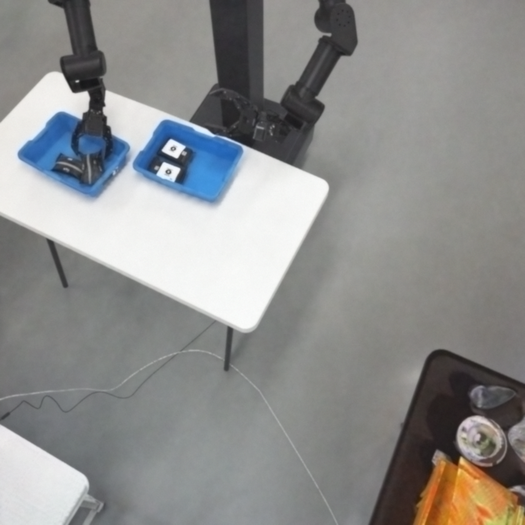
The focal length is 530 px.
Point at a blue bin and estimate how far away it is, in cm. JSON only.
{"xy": [225, 154], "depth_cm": 186.4}
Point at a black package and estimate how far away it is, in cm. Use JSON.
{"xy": [174, 154], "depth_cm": 184.8}
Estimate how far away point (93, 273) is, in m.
2.532
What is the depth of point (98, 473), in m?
2.127
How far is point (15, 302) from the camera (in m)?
2.460
